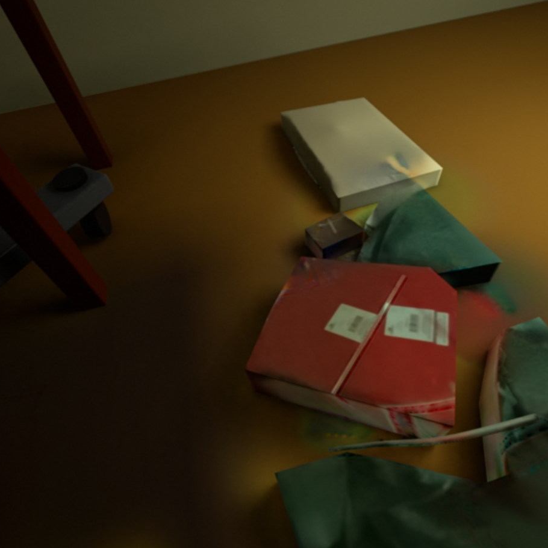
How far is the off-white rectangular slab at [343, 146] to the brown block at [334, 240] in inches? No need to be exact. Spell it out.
nine inches
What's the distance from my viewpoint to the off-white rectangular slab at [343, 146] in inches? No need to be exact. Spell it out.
twenty-eight inches
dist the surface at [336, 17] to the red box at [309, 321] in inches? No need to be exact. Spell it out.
forty-one inches
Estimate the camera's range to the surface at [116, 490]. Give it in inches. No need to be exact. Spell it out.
seventeen inches
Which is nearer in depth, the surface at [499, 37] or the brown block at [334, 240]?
the brown block at [334, 240]
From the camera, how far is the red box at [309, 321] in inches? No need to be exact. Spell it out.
nineteen inches
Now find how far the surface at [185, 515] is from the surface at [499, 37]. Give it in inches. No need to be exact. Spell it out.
fifty-four inches
